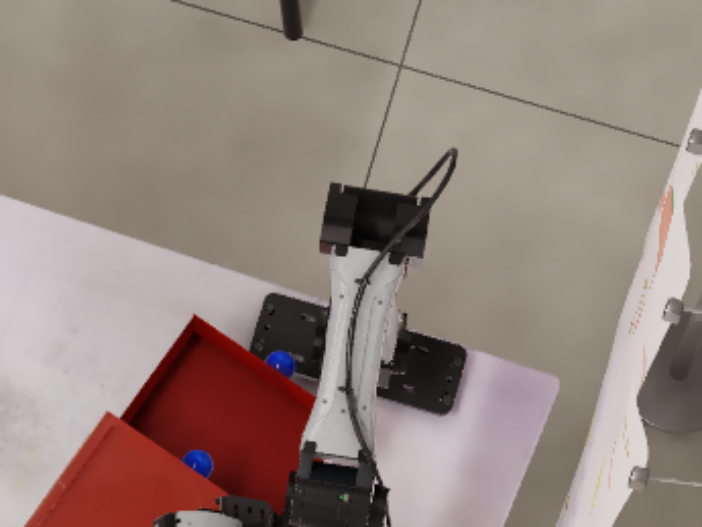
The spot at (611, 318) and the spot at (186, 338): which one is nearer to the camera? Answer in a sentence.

From the camera's viewpoint, the closer of the spot at (611, 318) and the spot at (186, 338) is the spot at (186, 338).

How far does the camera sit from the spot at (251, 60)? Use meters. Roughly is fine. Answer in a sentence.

Along the camera's viewing axis, the spot at (251, 60) is 5.5 metres out.

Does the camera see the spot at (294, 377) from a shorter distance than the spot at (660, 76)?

yes

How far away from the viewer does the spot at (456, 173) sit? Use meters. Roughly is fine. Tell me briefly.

The camera depth at the spot at (456, 173) is 5.5 metres.

